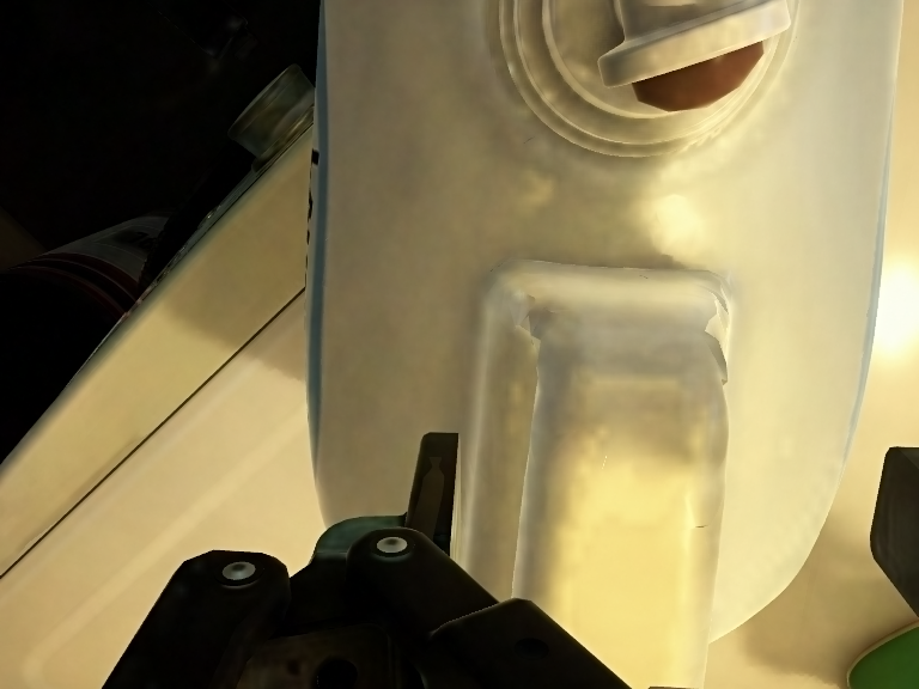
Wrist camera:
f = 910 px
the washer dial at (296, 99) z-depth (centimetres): 45.0
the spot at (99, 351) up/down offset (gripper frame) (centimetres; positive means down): 6.7
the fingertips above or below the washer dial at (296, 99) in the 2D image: below
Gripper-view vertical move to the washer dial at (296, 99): up
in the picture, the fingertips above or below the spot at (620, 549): above
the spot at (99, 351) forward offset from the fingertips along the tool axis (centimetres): 25.7
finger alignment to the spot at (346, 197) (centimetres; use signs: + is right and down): [-6.8, -3.7]
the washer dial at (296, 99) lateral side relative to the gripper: left
